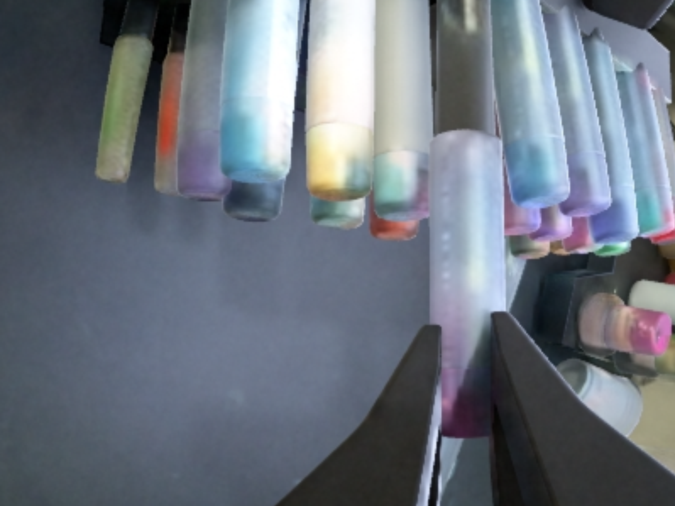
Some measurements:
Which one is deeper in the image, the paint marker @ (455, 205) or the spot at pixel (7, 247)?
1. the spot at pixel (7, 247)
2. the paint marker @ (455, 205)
1
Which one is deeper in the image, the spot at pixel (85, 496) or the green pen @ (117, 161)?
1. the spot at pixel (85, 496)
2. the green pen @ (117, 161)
1
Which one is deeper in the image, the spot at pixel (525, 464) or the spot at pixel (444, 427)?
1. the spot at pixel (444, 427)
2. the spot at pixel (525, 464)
1
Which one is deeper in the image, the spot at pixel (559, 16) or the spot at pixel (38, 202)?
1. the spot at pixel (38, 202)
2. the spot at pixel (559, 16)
1
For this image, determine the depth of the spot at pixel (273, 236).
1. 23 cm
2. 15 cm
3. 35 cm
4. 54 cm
1
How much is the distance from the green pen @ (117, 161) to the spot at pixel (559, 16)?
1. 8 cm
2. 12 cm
2
